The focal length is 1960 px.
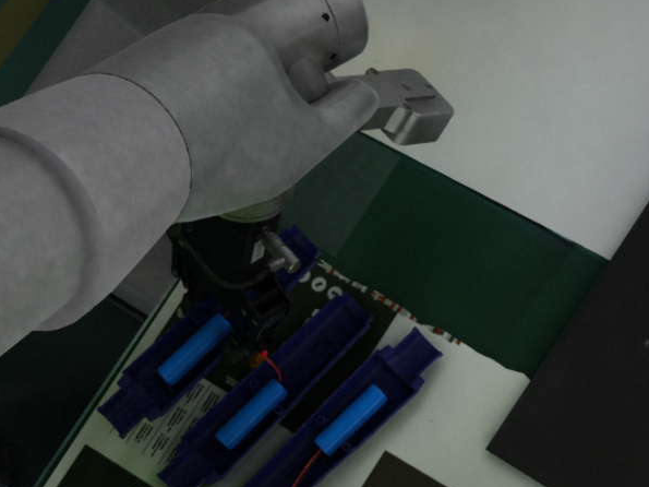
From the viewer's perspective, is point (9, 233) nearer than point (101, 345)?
Yes

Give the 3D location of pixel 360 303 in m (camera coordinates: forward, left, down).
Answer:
(1.264, -0.023, 0.038)

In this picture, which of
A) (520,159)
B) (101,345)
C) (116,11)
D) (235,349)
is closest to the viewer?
(235,349)

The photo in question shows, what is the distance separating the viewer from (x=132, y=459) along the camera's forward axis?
4.142ft

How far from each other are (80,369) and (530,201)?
3.119 ft

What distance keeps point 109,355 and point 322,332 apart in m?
0.89

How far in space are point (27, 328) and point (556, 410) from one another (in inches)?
20.50

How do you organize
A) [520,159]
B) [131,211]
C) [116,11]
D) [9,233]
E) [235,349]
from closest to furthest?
[9,233]
[131,211]
[235,349]
[520,159]
[116,11]

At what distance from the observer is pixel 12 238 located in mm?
740

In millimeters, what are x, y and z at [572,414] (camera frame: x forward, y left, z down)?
(1206, -152, 105)

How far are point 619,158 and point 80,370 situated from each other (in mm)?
983

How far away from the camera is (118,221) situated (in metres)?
0.78

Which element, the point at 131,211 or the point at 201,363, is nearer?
the point at 131,211

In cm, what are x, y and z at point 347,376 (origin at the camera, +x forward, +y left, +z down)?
(125.0, -1.5, 8.4)

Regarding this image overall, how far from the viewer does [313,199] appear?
1296 millimetres

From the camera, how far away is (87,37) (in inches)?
75.59

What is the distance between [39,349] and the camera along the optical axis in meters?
2.13

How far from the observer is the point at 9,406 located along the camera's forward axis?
211.6 centimetres

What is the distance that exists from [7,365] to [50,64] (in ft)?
1.24

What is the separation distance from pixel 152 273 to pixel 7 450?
0.35 metres

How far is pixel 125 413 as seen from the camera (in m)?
1.22

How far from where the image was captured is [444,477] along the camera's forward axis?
121.5 centimetres

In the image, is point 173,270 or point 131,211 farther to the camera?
point 173,270
